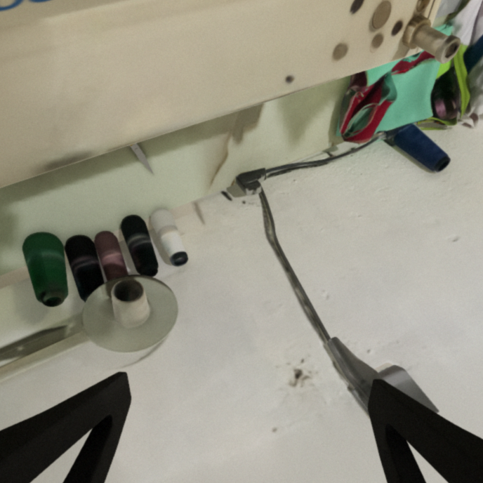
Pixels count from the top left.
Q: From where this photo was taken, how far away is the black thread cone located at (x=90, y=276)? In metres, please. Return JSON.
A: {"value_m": 0.465}
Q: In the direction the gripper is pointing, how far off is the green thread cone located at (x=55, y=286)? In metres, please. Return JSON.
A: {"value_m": 0.291}
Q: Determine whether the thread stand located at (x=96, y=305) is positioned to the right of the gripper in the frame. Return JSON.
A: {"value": false}
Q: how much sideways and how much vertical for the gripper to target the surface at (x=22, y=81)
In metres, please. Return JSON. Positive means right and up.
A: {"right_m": -0.122, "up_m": 0.115}
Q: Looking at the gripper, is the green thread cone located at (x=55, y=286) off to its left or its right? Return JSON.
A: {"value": "left"}
